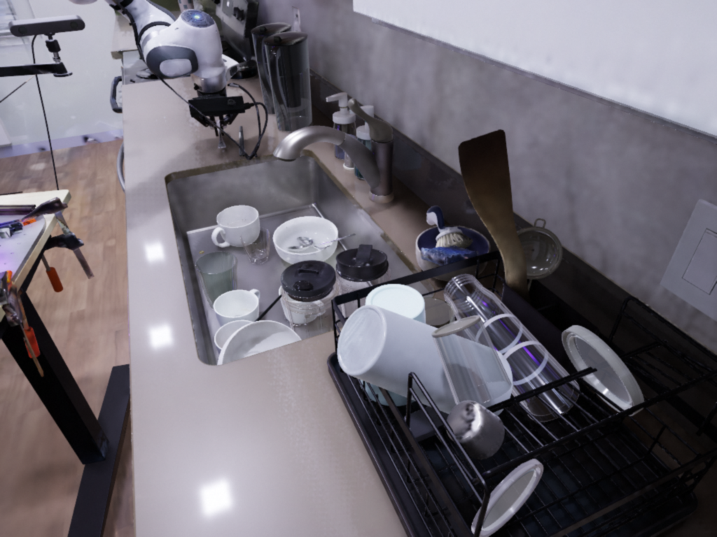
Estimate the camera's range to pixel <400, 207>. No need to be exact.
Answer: About 102 centimeters.
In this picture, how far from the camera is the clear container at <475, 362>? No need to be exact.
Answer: About 37 centimeters.
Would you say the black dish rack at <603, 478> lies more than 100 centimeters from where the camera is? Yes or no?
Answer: No.
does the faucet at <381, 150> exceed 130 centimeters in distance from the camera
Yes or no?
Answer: No.
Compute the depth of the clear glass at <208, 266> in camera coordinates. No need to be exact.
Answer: About 103 centimeters.
